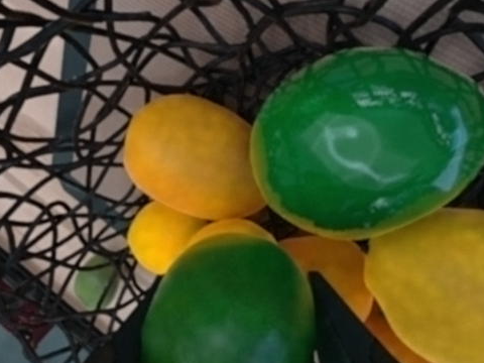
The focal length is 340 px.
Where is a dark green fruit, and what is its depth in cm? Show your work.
Position in the image: (248, 316)
Opposite edges: (141, 335), (315, 335)
Span in the image = 315 − 141 = 174 px
Real span ≈ 4.8 cm
Depth = focal length × real span / span in the image = 340 × 4.8 / 174 = 9.4 cm
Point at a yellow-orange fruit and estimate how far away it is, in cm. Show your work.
Position in the image: (215, 174)
Opposite edges: (179, 210), (221, 106)
Span in the image = √((221 − 179)² + (210 − 106)²) = 112 px
Real span ≈ 5.4 cm
Depth = focal length × real span / span in the image = 340 × 5.4 / 112 = 16.4 cm
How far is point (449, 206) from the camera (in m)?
0.156
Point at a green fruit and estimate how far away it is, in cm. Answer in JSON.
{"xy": [420, 112], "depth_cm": 9.8}
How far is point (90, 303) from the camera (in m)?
0.299
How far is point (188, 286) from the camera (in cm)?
9.5
